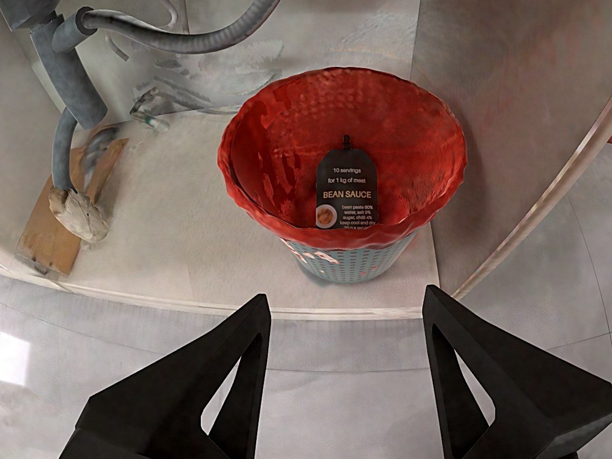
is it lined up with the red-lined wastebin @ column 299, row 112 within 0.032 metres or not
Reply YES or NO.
NO.
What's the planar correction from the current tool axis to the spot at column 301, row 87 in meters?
Adjust 0.063 metres to the left and 0.056 metres up.
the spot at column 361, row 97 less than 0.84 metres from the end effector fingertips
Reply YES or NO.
YES.
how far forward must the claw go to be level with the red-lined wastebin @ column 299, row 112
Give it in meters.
Approx. 0.369 metres.
